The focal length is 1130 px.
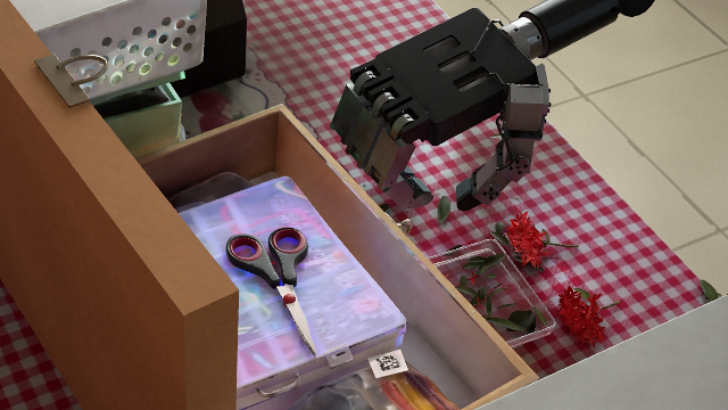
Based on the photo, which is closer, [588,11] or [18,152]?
[18,152]

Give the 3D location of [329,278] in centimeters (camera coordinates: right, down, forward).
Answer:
(-2.7, 5.8, 88.7)

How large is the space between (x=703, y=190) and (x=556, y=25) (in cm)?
135.1

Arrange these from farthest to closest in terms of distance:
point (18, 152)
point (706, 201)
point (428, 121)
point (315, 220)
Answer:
1. point (706, 201)
2. point (428, 121)
3. point (315, 220)
4. point (18, 152)

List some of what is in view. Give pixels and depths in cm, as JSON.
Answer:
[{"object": "white perforated basket", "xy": [123, 13], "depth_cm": 86.6}, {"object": "red flower sprig", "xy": [527, 235], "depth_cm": 109.6}, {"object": "green leaf cuttings", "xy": [522, 318], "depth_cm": 104.8}]

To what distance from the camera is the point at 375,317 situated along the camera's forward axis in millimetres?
855

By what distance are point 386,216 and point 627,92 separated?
172.7 cm

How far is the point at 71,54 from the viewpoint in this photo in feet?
2.83

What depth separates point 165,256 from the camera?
53.1 cm

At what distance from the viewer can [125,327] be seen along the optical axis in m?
0.60

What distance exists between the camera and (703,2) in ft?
9.24

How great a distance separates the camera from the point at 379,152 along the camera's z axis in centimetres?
104.6

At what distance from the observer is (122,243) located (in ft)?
1.79

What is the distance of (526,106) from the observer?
1.02 metres

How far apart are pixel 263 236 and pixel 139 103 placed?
16.6 centimetres

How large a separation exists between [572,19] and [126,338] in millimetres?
642

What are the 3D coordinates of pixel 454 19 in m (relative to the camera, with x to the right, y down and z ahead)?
(0.088, -0.179, 1.095)

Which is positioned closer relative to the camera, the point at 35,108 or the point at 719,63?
the point at 35,108
